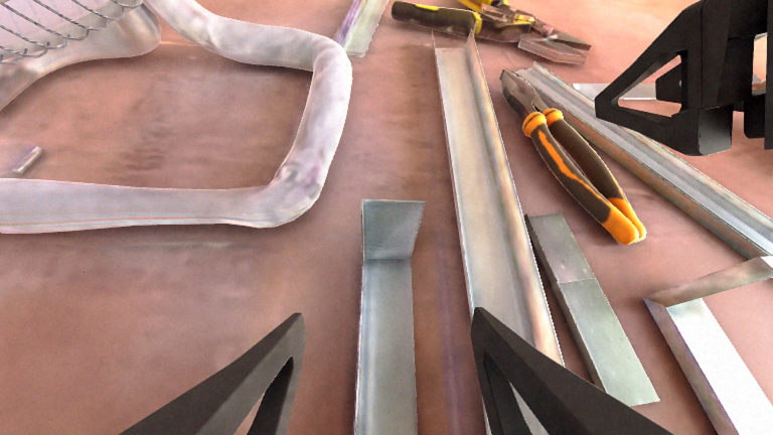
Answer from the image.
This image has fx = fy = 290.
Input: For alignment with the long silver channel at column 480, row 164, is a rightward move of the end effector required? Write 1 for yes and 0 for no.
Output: 1
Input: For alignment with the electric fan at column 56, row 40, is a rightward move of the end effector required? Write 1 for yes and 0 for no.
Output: 0
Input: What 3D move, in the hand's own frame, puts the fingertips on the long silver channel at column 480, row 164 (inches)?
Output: right by 3.3 in / up by 0.5 in / forward by 7.0 in
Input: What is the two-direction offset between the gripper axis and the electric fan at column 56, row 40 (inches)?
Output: left by 7.5 in / up by 4.1 in
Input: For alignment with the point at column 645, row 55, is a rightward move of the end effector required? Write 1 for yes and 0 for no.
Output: 1
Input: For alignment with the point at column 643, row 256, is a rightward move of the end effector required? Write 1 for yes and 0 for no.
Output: 1
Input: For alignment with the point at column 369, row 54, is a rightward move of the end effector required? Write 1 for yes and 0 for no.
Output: 0
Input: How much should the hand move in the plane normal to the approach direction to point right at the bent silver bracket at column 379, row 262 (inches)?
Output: left by 0.3 in / down by 1.6 in
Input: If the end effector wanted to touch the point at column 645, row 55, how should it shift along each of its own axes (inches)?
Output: right by 5.4 in / up by 3.7 in / forward by 3.8 in
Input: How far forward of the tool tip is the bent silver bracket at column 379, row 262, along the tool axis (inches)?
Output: about 3.9 in
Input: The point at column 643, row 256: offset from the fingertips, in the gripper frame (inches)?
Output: right by 7.6 in / down by 1.5 in / forward by 4.2 in
